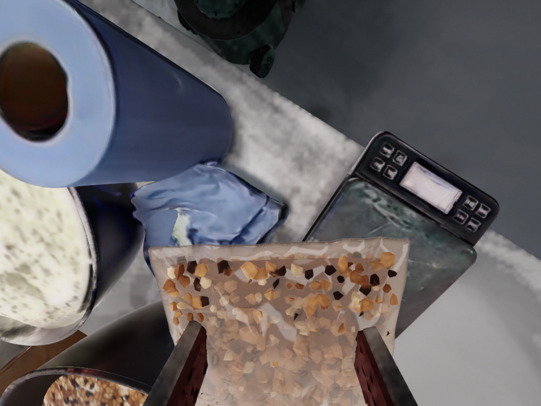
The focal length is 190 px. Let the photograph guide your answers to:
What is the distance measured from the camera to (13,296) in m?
0.24

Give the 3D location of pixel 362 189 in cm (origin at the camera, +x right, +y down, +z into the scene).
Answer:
(11.0, -1.7, 22.0)

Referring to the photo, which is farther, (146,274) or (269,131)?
(146,274)

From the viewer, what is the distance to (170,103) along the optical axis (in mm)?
176

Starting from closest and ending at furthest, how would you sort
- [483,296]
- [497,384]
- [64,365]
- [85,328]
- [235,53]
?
[64,365] < [483,296] < [497,384] < [85,328] < [235,53]

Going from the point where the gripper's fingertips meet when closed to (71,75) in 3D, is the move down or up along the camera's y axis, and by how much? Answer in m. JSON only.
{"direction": "up", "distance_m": 0.133}

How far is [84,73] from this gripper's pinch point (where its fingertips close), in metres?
0.18

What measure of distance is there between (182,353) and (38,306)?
12.69 inches

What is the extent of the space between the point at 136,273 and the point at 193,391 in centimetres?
40.2

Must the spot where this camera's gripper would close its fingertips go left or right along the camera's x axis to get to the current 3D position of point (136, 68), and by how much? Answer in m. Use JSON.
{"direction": "left", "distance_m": 0.102}

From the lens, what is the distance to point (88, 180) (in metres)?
0.15

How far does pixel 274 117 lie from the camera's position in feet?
0.88

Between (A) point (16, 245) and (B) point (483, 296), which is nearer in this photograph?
(A) point (16, 245)

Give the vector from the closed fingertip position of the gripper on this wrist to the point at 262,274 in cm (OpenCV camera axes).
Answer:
(-0.9, -2.6, -2.0)

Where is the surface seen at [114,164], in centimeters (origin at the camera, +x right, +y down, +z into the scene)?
(-11.1, -2.9, 15.0)

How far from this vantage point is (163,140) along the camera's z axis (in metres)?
0.18

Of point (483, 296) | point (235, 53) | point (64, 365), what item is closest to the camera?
point (64, 365)

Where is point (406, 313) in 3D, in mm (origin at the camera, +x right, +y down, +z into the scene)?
(180, 143, 240)

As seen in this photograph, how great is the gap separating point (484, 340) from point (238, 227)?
16.31 inches

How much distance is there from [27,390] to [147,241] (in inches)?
7.73

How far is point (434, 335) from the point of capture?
0.953ft

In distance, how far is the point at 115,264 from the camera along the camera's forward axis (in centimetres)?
25.4

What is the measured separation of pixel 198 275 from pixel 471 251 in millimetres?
294

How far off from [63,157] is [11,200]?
133 millimetres

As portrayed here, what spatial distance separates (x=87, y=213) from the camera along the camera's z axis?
0.21 metres

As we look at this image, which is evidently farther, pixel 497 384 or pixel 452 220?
pixel 497 384

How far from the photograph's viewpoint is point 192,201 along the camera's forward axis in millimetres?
252
